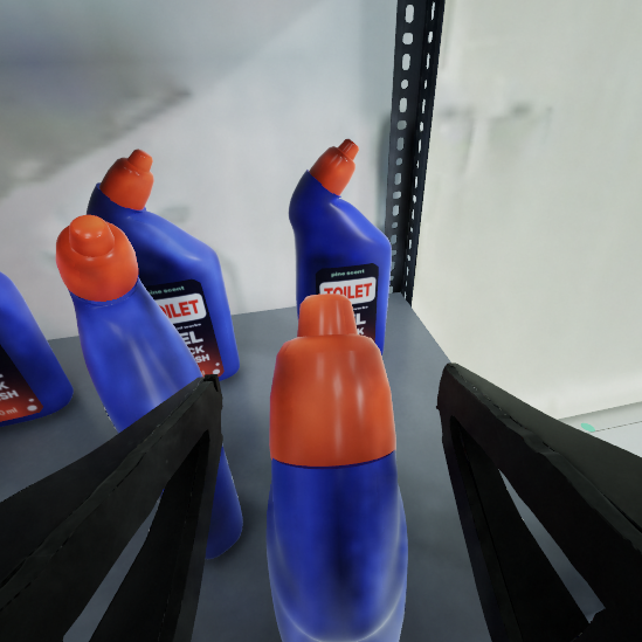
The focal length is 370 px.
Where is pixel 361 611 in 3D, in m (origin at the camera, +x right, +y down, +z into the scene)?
(0.009, 0.062, 0.080)

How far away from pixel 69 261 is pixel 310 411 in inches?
5.23

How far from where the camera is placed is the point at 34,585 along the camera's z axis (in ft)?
0.131

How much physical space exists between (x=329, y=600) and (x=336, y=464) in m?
0.028

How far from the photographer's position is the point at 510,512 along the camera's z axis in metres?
0.078

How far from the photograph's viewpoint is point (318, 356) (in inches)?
3.30

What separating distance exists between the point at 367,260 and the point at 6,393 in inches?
13.20

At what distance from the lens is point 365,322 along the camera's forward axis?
36.2 centimetres

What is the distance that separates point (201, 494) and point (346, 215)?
0.848 ft

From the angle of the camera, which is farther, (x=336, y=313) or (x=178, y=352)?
(x=178, y=352)

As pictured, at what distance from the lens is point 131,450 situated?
6.2 centimetres

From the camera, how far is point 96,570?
0.161 ft

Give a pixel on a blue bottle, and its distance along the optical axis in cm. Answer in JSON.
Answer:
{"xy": [336, 508], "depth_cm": 7.7}

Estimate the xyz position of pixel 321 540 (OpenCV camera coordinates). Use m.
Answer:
(0.000, 0.045, 0.077)

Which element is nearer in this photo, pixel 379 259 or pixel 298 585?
pixel 298 585

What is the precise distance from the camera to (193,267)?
12.21 inches

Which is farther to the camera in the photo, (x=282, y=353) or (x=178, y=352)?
(x=178, y=352)

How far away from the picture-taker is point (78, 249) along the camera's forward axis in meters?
0.153
